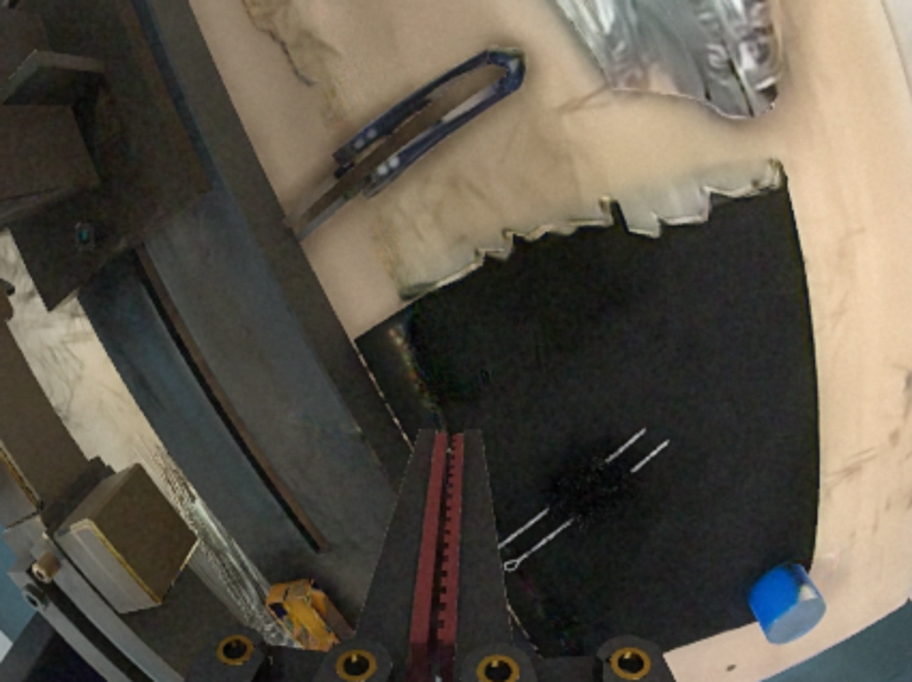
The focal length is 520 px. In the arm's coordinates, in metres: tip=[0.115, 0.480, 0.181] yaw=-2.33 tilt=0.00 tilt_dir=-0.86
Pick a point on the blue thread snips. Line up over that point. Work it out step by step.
Blue thread snips: pixel (520, 67)
Going straight down, the gripper lands at: (460, 339)
Gap right in the image ≈ 0.025 m
Gap up in the image ≈ 0.122 m
Image right, in the arm's axes = (cos(yaw), sin(yaw)) = (cos(-2.33), sin(-2.33)) = (-0.688, -0.725)
Image up, in the arm's axes = (-sin(yaw), cos(yaw)) = (0.725, -0.688)
Move = gap right × image right + gap up × image up = 0.025 × (-0.688, -0.725) + 0.122 × (0.725, -0.688) = (0.071, -0.102) m
Goal = tip + move = (0.115, 0.480) + (0.071, -0.102) = (0.186, 0.378) m
Distance to move = √(0.071² + (-0.102)²) = 0.124 m
Already lined up (within 0.02 m)? 0.124 ≥ 0.02, so no
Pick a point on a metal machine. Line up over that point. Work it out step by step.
Metal machine: pixel (76, 97)
Going straight down, the gripper lands at: (460, 339)
Gap right in the image ≈ -0.150 m
Gap up in the image ≈ 0.124 m
Image right, in the arm's axes = (cos(yaw), sin(yaw)) = (cos(-2.33), sin(-2.33)) = (-0.688, -0.725)
Image up, in the arm's axes = (-sin(yaw), cos(yaw)) = (0.725, -0.688)
Move = gap right × image right + gap up × image up = -0.150 × (-0.688, -0.725) + 0.124 × (0.725, -0.688) = (0.193, 0.023) m
Goal = tip + move = (0.115, 0.480) + (0.193, 0.023) = (0.308, 0.503) m
Distance to move = √(0.193² + 0.023²) = 0.194 m
Already lined up (within 0.02 m)? 0.194 ≥ 0.02, so no
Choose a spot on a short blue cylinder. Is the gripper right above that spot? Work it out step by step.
Short blue cylinder: pixel (777, 595)
Going straight down, the gripper lands at: (460, 339)
Gap right in the image ≈ 0.213 m
Gap up in the image ≈ -0.174 m
Image right, in the arm's axes = (cos(yaw), sin(yaw)) = (cos(-2.33), sin(-2.33)) = (-0.688, -0.725)
Image up, in the arm's axes = (-sin(yaw), cos(yaw)) = (0.725, -0.688)
Move = gap right × image right + gap up × image up = 0.213 × (-0.688, -0.725) + (-0.174) × (0.725, -0.688) = (-0.273, -0.035) m
Goal = tip + move = (0.115, 0.480) + (-0.273, -0.035) = (-0.158, 0.445) m
Distance to move = √((-0.273)² + (-0.035)²) = 0.275 m
Lined up (within 0.02 m)? 0.275 ≥ 0.02, so no
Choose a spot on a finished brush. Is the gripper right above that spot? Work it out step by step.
Finished brush: pixel (591, 513)
Going straight down, the gripper lands at: (460, 339)
Gap right in the image ≈ 0.070 m
Gap up in the image ≈ -0.095 m
Image right, in the arm's axes = (cos(yaw), sin(yaw)) = (cos(-2.33), sin(-2.33)) = (-0.688, -0.725)
Image up, in the arm's axes = (-sin(yaw), cos(yaw)) = (0.725, -0.688)
Move = gap right × image right + gap up × image up = 0.070 × (-0.688, -0.725) + (-0.095) × (0.725, -0.688) = (-0.117, 0.015) m
Goal = tip + move = (0.115, 0.480) + (-0.117, 0.015) = (-0.002, 0.495) m
Distance to move = √((-0.117)² + 0.015²) = 0.118 m
Lined up (within 0.02 m)? 0.118 ≥ 0.02, so no
